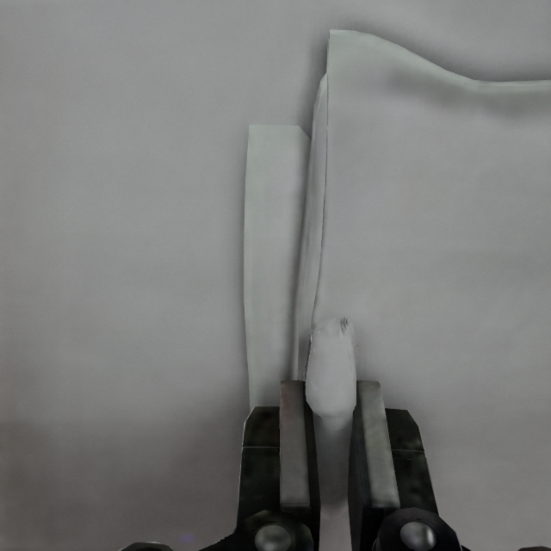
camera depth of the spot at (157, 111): 5 inches
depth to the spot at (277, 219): 5 inches
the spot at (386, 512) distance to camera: 4 inches
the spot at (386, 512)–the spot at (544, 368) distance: 2 inches
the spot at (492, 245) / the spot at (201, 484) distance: 3 inches
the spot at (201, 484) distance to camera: 6 inches
